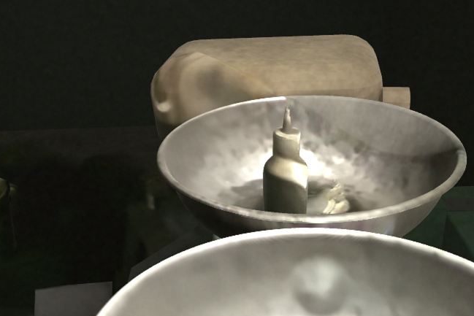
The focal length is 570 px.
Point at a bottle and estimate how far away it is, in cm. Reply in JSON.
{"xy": [281, 167], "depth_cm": 56.2}
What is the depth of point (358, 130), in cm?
72.7
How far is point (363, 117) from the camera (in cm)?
72.2
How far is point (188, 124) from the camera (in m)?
0.70
